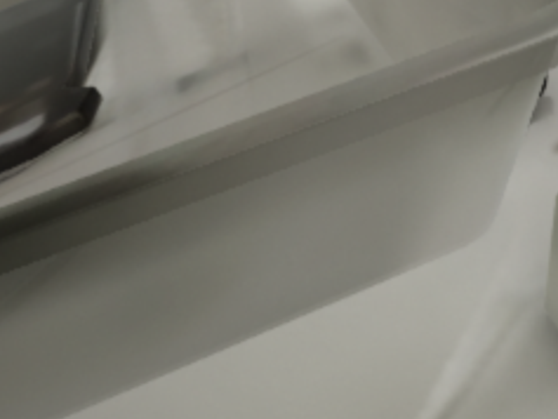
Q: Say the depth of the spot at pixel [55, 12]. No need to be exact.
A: about 32 cm
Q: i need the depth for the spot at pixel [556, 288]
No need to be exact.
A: about 8 cm
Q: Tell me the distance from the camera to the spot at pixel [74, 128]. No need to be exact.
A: about 21 cm
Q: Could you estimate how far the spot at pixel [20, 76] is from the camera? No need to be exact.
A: about 26 cm
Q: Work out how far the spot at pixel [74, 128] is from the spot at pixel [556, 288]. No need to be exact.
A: about 19 cm
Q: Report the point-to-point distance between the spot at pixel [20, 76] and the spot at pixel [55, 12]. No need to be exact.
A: about 8 cm
